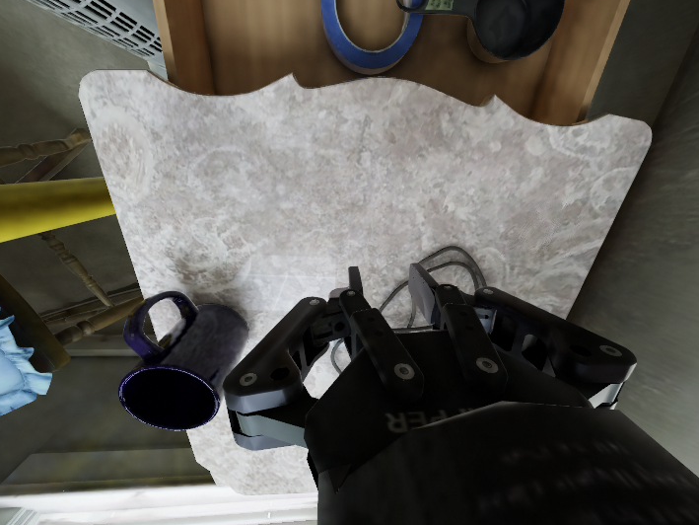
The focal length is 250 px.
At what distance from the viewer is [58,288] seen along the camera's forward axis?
0.877 m

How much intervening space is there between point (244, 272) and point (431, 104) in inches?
9.96

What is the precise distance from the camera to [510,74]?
30.8cm

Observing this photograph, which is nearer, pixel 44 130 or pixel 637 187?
pixel 637 187

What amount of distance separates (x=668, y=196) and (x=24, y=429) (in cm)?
129.3

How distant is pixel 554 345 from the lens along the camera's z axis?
8.9 cm

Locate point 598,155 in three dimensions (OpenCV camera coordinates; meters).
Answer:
(0.254, -0.108, 0.249)

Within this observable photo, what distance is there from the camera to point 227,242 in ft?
0.880

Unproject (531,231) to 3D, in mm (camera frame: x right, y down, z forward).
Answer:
(207, -35, 279)

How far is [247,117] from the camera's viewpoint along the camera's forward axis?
8.83 inches

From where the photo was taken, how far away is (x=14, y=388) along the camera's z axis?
1.568 ft

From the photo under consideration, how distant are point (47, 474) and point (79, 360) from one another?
0.404 meters

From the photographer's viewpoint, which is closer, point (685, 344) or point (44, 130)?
point (685, 344)

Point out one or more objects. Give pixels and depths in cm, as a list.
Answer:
- blue tape roll [382,62]: 27.7 cm
- dark blue mug [191,396]: 26.9 cm
- black measuring cup [492,32]: 28.9 cm

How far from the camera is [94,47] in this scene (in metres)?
0.630

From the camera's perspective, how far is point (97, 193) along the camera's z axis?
405 millimetres

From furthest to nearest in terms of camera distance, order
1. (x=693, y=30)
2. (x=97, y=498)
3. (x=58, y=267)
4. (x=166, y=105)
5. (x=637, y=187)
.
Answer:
1. (x=58, y=267)
2. (x=97, y=498)
3. (x=693, y=30)
4. (x=637, y=187)
5. (x=166, y=105)

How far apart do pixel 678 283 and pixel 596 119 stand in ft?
0.576
